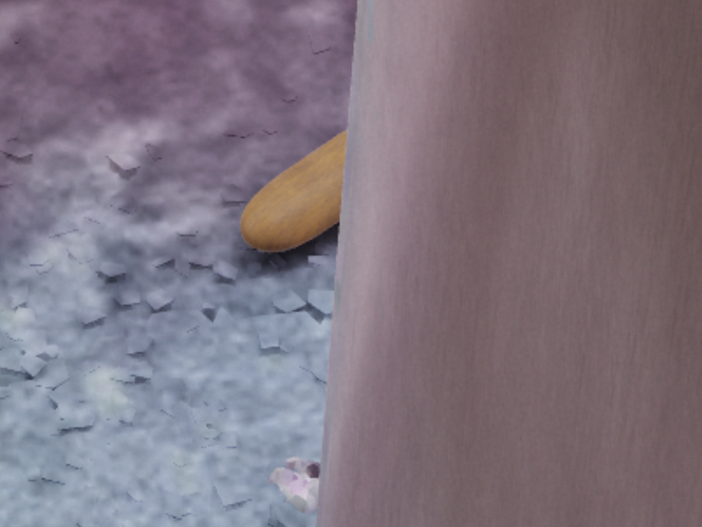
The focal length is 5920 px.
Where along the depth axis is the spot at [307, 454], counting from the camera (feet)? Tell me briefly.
Estimated at 7.3 feet.

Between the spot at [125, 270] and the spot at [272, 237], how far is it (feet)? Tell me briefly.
About 0.2 feet apart.

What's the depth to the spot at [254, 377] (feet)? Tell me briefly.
Somewhere near 7.4 feet.

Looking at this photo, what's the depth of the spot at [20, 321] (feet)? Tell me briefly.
Its depth is about 7.4 feet.

